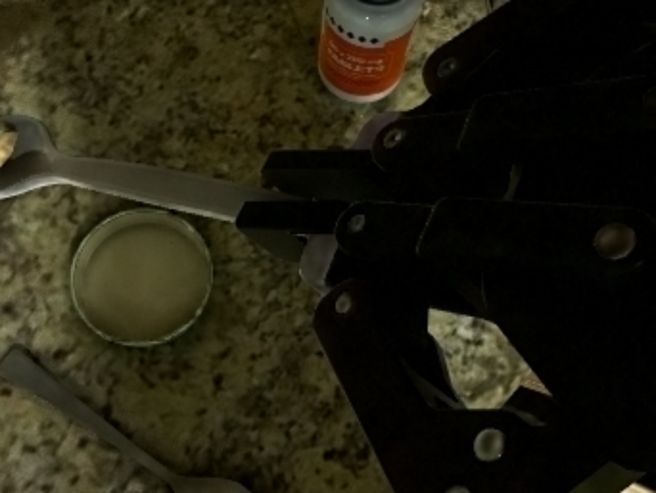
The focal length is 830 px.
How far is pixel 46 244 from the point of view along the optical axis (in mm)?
446

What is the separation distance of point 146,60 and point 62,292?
0.488ft

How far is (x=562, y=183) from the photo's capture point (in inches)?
5.74

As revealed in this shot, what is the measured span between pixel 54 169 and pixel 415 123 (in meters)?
0.14

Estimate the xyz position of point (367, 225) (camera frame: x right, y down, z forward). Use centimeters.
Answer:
(0.8, -0.4, 16.7)

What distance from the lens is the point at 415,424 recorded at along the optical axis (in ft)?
0.45

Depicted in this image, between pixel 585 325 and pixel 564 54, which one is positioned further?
pixel 564 54

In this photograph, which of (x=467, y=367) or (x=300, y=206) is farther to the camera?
(x=467, y=367)

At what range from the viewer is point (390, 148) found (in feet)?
0.57

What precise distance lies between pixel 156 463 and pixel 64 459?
0.156 feet

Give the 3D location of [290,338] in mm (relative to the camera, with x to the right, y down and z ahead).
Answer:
(-20, 49, 439)

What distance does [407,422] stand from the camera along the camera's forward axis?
13.8cm

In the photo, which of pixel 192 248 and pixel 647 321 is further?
pixel 192 248

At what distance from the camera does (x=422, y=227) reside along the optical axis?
15.7 centimetres

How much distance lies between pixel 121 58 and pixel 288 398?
0.735 feet

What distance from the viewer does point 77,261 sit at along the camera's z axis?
42.8 centimetres

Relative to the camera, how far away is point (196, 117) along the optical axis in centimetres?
47.5
